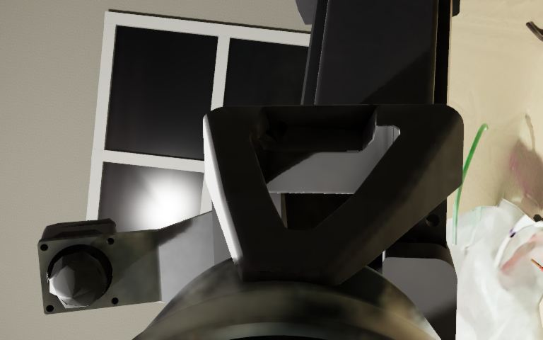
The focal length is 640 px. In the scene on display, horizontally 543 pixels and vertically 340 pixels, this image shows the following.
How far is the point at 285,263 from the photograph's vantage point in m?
0.103

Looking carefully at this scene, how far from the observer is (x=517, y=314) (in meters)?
0.399

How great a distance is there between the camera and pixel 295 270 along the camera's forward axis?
102 millimetres

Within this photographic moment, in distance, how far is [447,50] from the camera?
33.6 centimetres

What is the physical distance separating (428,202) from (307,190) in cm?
3.2

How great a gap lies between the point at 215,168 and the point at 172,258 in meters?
0.081

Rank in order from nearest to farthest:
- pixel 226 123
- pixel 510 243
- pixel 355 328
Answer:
1. pixel 355 328
2. pixel 226 123
3. pixel 510 243

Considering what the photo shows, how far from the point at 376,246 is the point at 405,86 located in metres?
0.223

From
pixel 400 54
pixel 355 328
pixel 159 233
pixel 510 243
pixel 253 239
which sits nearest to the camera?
pixel 355 328

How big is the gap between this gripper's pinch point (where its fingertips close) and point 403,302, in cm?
3.4

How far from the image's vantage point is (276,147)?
0.161 metres

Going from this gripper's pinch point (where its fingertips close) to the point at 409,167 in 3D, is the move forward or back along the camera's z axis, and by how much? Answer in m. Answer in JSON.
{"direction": "forward", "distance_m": 0.033}

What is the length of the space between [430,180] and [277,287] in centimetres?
5.6

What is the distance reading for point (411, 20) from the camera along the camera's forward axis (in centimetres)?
34.1

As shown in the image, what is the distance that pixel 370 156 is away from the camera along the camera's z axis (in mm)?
155

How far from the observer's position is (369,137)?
15.9cm

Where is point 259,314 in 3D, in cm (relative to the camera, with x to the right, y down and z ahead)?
(-0.2, 1.9, 8.4)

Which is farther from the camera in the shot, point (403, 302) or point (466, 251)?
point (466, 251)

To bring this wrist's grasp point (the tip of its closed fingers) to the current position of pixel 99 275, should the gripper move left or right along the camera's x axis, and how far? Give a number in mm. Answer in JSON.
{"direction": "left", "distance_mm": 57}

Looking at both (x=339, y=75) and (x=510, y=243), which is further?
(x=510, y=243)

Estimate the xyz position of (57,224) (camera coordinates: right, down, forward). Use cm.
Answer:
(-7.7, 1.9, 22.8)

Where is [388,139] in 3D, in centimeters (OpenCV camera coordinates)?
(2.8, -0.7, 15.3)

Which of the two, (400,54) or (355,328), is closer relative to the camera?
(355,328)

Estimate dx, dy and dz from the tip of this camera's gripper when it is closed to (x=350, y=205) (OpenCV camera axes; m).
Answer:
(0.013, -0.042, 0.020)

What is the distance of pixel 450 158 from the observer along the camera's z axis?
0.495ft

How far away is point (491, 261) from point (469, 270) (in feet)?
0.053

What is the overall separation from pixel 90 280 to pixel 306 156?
0.089 meters
